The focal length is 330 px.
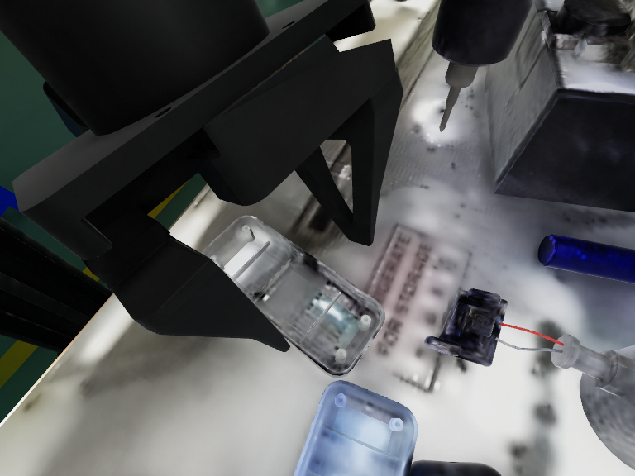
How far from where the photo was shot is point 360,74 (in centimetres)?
9.9

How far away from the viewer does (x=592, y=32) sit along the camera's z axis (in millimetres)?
165

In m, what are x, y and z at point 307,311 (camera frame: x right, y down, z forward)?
(-0.006, 0.041, 0.181)

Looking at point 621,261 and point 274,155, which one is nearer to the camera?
point 274,155

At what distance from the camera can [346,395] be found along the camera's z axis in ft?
0.52

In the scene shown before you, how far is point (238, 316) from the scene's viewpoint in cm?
9.5

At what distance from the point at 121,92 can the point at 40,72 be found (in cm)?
2.2

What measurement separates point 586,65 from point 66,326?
1.950ft

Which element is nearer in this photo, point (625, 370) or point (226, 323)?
point (226, 323)

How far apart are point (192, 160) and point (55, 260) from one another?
1.410 ft

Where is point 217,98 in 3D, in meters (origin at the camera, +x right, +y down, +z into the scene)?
(-0.022, -0.030, 0.071)

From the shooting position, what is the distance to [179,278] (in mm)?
75

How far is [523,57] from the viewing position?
20.3 centimetres

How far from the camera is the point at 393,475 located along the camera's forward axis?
5.59 inches

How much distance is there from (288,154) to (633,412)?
164mm

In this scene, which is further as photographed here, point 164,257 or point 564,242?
point 564,242

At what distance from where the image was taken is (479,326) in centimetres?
15.7
